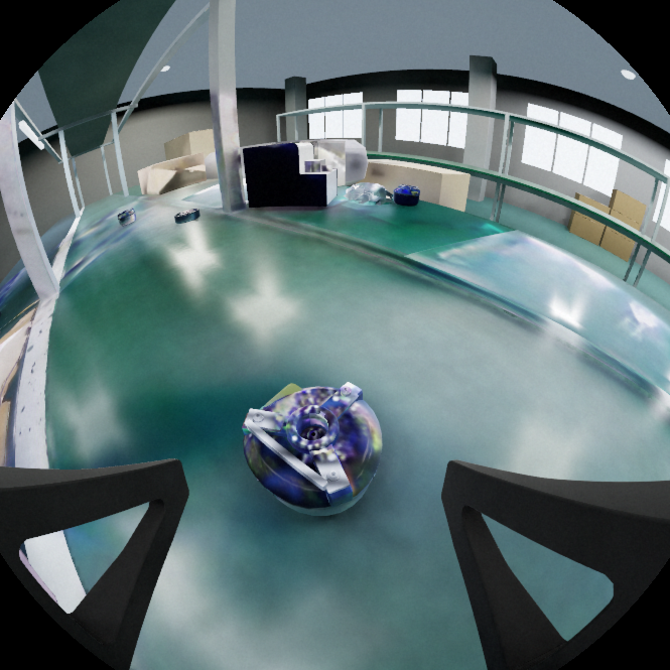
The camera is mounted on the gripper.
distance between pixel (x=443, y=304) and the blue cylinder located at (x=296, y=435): 21.2 cm
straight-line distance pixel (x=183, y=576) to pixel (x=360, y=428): 12.2 cm
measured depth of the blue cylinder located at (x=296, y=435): 10.8 cm
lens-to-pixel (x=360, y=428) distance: 11.7 cm
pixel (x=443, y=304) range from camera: 26.3 cm
